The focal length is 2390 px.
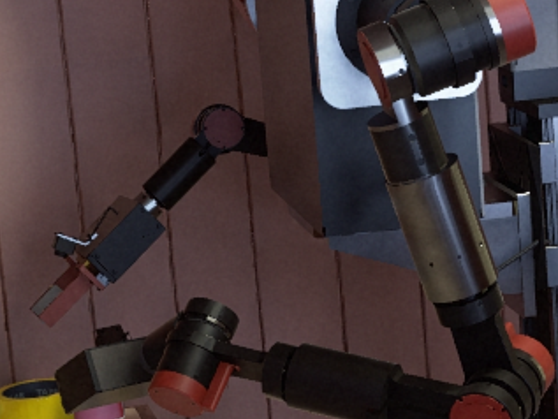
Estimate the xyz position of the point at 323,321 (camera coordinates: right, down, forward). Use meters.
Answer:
(0.060, 0.152, 3.248)

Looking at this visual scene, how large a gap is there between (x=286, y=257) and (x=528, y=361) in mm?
1136

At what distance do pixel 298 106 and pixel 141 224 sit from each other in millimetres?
431

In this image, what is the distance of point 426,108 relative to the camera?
201.7cm

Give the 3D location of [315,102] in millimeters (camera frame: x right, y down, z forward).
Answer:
(35, -100, 2247)

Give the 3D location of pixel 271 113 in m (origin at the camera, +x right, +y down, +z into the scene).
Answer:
(-0.007, -0.100, 2.488)

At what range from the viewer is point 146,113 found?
10.341ft

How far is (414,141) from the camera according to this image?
6.593 ft

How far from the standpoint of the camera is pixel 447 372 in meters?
3.30

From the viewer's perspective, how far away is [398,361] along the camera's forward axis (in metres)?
3.28

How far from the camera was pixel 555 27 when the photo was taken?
7.870ft

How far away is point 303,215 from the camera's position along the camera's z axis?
236.8 cm

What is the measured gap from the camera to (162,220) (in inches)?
125.18

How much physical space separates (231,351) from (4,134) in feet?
3.45

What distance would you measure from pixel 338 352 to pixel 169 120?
1092mm

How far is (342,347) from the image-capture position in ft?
10.69

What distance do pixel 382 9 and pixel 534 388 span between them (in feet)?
1.18
